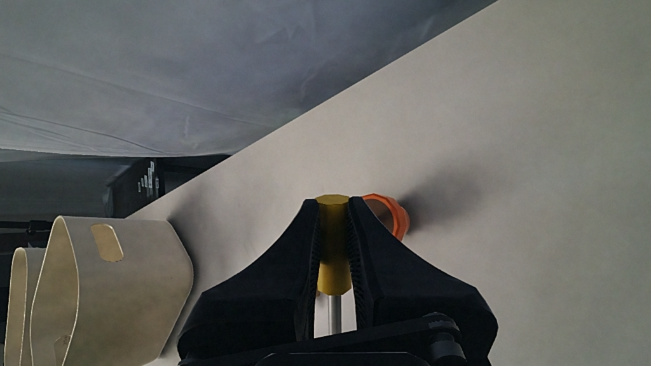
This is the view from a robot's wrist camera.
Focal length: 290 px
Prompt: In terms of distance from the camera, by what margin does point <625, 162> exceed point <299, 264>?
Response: The extra depth of point <625, 162> over point <299, 264> is 9.9 centimetres.

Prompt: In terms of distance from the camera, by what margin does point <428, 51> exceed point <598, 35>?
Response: The extra depth of point <428, 51> over point <598, 35> is 6.7 centimetres.

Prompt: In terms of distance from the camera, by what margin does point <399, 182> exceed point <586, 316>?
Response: The extra depth of point <399, 182> over point <586, 316> is 8.1 centimetres.

